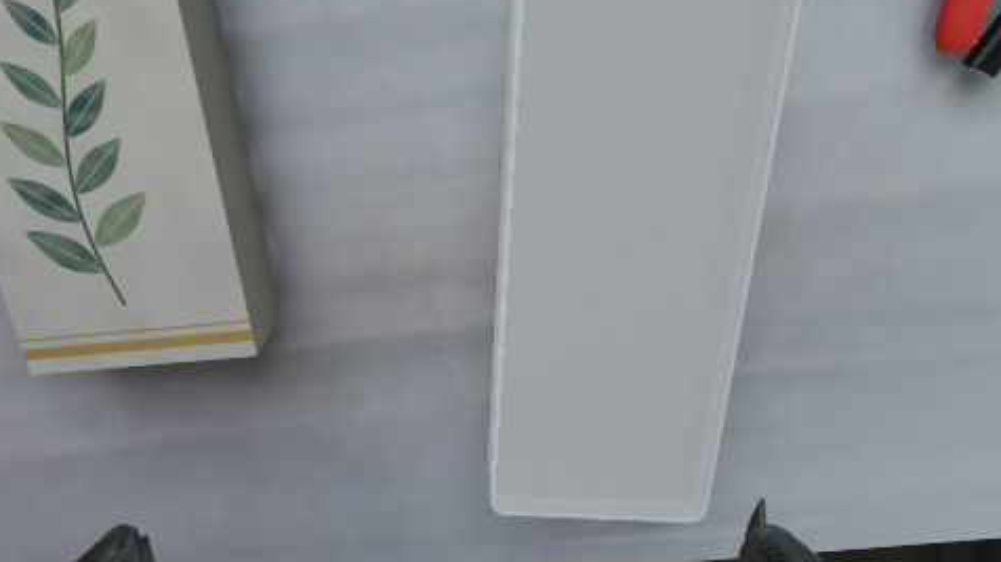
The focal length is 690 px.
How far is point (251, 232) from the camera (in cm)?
20.6
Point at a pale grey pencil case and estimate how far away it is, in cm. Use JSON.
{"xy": [631, 369], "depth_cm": 20.2}
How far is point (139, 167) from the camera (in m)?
0.183
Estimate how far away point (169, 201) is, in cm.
18.6
